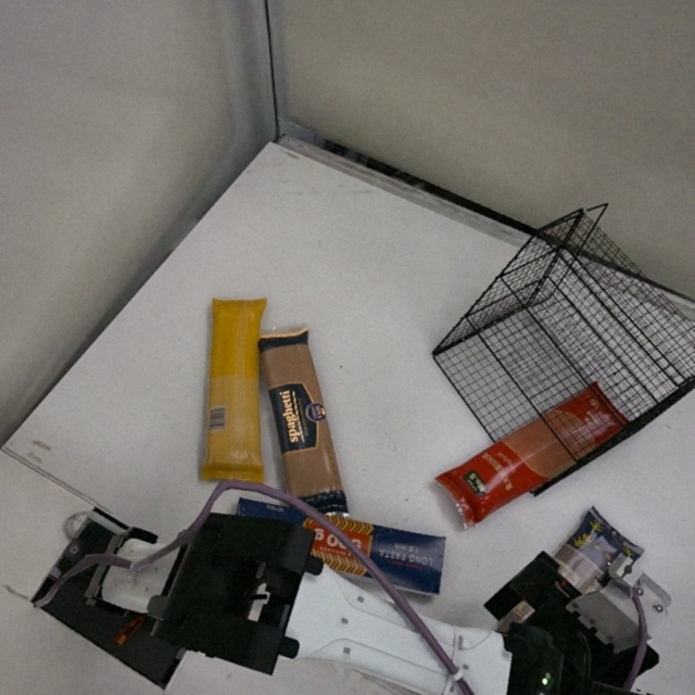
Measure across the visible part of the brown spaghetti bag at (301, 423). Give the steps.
Physical size ≈ 7.4 cm
Edge pixels: (275, 429), (326, 418)
Size in pixels = sqrt((326 - 275)^2 + (429 - 418)^2) = 52 px
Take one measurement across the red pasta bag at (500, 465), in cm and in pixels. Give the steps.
Physical size ≈ 7.8 cm
Edge pixels: (488, 446), (519, 497)
Size in pixels = sqrt((519 - 488)^2 + (497 - 446)^2) = 60 px
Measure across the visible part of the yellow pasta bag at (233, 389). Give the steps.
Physical size ≈ 7.3 cm
Edge pixels: (208, 389), (259, 390)
Size in pixels = sqrt((259 - 208)^2 + (390 - 389)^2) = 51 px
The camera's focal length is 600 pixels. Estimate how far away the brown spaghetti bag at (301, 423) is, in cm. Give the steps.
Depth = focal length * physical size / size in pixels = 600 * 7.4 / 52 = 85.4 cm
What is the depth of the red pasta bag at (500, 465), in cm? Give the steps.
Depth = focal length * physical size / size in pixels = 600 * 7.8 / 60 = 78.0 cm
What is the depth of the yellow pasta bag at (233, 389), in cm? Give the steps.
Depth = focal length * physical size / size in pixels = 600 * 7.3 / 51 = 85.9 cm
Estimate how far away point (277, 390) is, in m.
0.865
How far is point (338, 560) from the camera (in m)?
0.747
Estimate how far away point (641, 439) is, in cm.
88.0
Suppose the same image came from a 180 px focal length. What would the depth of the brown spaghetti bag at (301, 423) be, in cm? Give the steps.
Depth = focal length * physical size / size in pixels = 180 * 7.4 / 52 = 25.6 cm
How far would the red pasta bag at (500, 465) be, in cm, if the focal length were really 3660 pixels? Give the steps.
Depth = focal length * physical size / size in pixels = 3660 * 7.8 / 60 = 475.8 cm
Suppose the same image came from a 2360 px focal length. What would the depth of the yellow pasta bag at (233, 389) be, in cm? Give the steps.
Depth = focal length * physical size / size in pixels = 2360 * 7.3 / 51 = 337.8 cm
